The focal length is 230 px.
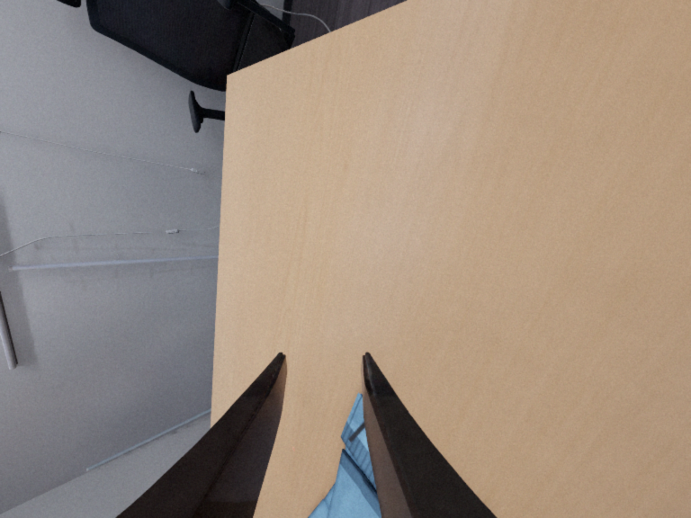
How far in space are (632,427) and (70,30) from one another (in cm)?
194.7

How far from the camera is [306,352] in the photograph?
38.2 centimetres

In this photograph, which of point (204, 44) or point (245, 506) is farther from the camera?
point (204, 44)

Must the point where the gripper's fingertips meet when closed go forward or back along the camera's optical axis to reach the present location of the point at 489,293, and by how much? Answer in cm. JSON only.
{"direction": "forward", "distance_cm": 8.5}

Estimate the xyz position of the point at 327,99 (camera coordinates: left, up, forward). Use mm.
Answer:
(24, 208, 306)

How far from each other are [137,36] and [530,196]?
1.685 metres

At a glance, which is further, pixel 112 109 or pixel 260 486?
pixel 112 109

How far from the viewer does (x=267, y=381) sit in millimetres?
83

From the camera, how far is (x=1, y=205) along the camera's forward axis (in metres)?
1.066

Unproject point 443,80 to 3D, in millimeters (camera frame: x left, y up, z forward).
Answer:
(-84, 154, 202)

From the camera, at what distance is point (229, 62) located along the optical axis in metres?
1.259

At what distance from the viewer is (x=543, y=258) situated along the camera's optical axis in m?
0.163

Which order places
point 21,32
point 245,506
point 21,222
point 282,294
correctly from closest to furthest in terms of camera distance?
point 245,506 → point 282,294 → point 21,32 → point 21,222

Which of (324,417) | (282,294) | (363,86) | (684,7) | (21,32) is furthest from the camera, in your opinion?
(21,32)

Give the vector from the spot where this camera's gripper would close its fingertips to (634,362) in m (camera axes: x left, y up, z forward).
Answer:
(-0.178, -0.014, 0.035)

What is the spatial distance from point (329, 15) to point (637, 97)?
169.9cm

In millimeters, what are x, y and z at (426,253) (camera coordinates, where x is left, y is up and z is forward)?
(-77, 6, 224)

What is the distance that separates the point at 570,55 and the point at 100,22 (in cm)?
168.7

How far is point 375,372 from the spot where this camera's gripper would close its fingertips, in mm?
25

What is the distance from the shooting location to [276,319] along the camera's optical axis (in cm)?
44.7

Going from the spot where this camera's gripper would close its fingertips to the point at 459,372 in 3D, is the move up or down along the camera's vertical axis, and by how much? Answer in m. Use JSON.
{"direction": "down", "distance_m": 0.055}

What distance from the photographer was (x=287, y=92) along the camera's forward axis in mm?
369

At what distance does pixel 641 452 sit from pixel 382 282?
0.661 ft

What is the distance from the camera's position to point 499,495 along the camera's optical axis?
0.634 ft

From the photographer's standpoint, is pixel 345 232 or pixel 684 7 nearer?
pixel 684 7

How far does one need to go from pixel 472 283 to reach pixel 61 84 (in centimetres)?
180.7

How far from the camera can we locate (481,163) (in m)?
0.186
